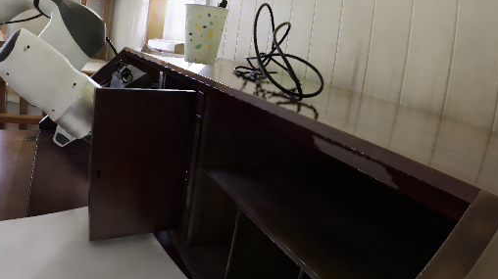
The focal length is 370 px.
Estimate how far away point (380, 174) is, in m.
0.20
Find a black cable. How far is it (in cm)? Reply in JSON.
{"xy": [256, 74], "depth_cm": 54.5}
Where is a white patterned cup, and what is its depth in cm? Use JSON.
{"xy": [208, 28], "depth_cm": 66.4}
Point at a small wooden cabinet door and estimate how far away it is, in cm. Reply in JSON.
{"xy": [153, 188], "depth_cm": 51.6}
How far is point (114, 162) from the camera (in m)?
0.47
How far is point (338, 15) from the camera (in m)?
0.64
